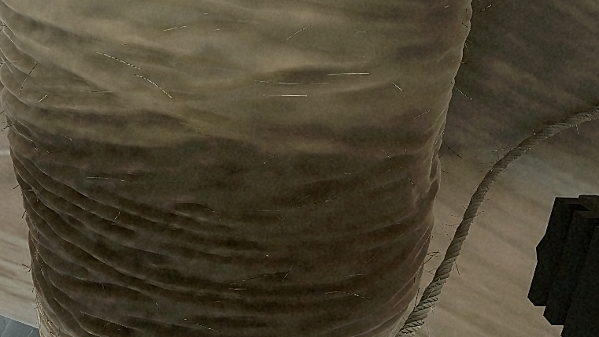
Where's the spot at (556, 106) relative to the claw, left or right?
right

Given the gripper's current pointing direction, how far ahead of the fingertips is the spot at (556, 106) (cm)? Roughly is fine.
6

